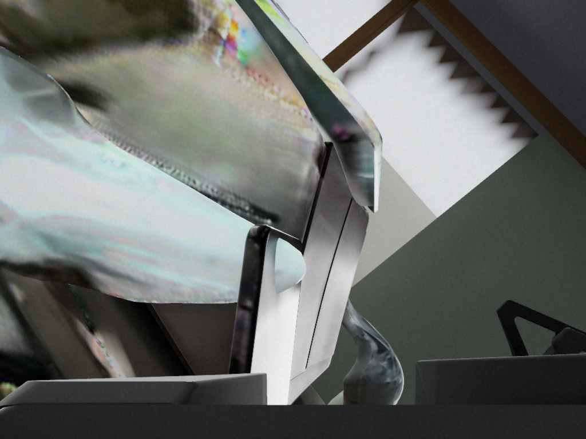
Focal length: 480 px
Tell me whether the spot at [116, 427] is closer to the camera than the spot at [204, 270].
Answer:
yes
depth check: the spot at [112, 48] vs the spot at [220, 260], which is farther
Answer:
the spot at [112, 48]
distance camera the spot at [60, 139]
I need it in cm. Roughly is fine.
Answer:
23 centimeters
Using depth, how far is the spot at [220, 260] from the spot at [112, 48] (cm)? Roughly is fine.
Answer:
14 centimeters
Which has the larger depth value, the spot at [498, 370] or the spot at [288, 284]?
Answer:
the spot at [288, 284]
